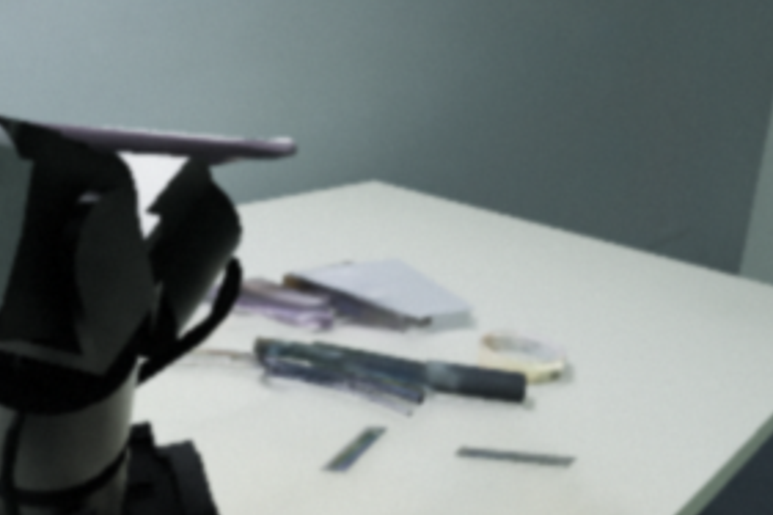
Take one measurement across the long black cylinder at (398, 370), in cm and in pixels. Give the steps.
Actual size ≈ 24.3 cm
Endpoints: (253, 348), (524, 389)
Apparent size = sqrt((524 - 253)^2 + (389 - 348)^2) = 274 px
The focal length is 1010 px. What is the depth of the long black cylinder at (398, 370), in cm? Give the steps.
Distance = focal length * actual size / apparent size = 1010 * 24.3 / 274 = 89.6 cm
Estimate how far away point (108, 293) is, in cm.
30.3
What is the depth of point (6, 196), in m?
0.26
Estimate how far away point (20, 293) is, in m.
0.27
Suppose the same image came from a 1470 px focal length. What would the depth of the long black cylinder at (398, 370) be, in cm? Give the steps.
Distance = focal length * actual size / apparent size = 1470 * 24.3 / 274 = 130.4 cm
